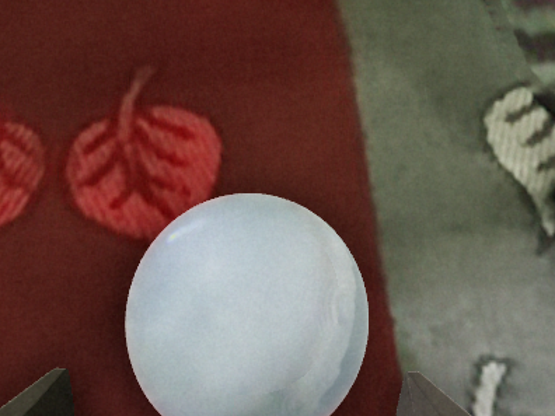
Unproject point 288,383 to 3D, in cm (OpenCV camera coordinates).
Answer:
(0.2, 3.4, 9.9)

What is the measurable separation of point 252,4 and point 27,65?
0.264 feet

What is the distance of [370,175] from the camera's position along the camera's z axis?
0.160m

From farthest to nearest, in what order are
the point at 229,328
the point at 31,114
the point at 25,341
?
the point at 31,114 > the point at 25,341 > the point at 229,328

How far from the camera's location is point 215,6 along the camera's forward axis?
176 mm

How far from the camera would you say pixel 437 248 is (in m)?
0.154

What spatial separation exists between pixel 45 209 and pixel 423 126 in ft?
0.403

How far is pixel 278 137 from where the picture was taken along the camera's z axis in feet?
0.527

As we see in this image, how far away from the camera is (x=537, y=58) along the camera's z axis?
0.562 ft

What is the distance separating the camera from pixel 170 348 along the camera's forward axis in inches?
3.96

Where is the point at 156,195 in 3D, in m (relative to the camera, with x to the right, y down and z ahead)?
(-0.037, -0.004, 0.153)

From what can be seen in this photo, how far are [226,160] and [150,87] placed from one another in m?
0.037

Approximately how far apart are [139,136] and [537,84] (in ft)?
0.438

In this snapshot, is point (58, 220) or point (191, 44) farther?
point (191, 44)

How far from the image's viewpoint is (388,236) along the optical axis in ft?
0.505

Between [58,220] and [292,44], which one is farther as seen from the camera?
[292,44]

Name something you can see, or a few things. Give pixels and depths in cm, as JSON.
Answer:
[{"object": "bluish white ball", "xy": [240, 306], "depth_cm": 9.8}]

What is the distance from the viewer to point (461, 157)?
0.164m
